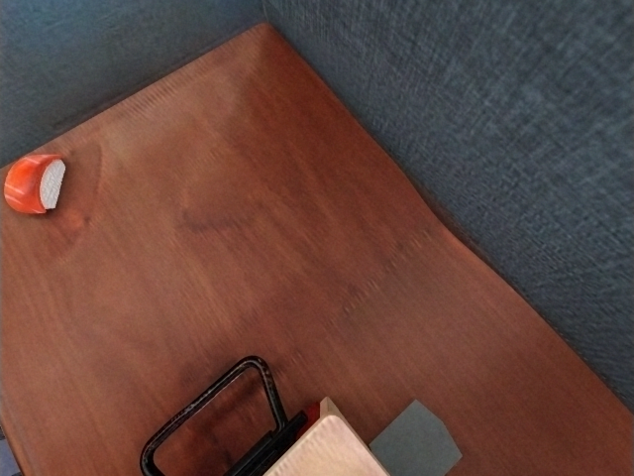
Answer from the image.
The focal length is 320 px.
Looking at the spot at (567, 291) and the black drawer handle at (253, 459), the camera sits closer to the black drawer handle at (253, 459).
When the spot at (464, 101) and the spot at (521, 273) are compared by distance to the camera, the closer is the spot at (464, 101).
In this image, the depth of the spot at (104, 87) is roughly 36.3 centimetres.
The range from the camera to the spot at (109, 267) is 28.7 centimetres.
